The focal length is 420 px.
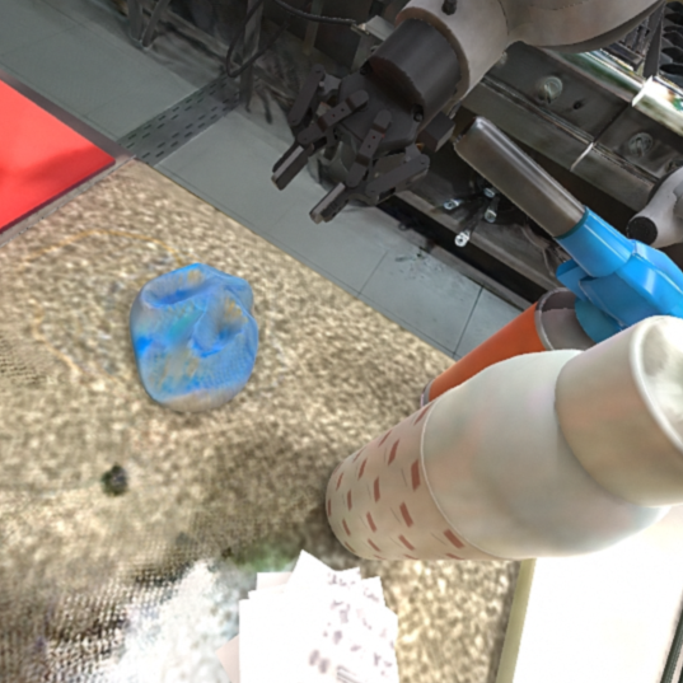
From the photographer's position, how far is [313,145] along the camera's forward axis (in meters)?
0.37

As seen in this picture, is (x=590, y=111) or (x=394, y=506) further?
(x=590, y=111)

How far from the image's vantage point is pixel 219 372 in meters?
0.32

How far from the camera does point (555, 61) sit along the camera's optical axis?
107.1 centimetres

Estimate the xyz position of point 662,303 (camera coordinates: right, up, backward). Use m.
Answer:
(0.156, 0.019, -0.208)

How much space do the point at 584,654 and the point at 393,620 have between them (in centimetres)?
18.8

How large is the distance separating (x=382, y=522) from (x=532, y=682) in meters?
0.18

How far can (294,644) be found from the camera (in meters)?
0.20

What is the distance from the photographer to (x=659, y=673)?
0.33 metres

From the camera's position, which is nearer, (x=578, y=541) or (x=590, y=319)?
(x=578, y=541)

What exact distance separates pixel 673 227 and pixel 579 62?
480 millimetres

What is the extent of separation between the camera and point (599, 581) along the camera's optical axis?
349 millimetres

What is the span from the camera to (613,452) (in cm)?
11.9

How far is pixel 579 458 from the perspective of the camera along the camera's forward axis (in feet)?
0.42

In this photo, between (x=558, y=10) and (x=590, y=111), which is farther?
(x=590, y=111)

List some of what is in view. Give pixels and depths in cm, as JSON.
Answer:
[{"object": "blue cloth", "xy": [178, 359], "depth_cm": 31.9}, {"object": "white order slips", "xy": [312, 670], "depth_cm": 19.2}, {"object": "dark chopsticks", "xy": [674, 651], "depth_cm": 33.8}, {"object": "white patterned bottle", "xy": [520, 482], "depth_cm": 14.1}]

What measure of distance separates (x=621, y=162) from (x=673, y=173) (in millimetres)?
310

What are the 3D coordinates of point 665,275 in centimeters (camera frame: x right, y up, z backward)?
(15.5, 3.2, -20.3)
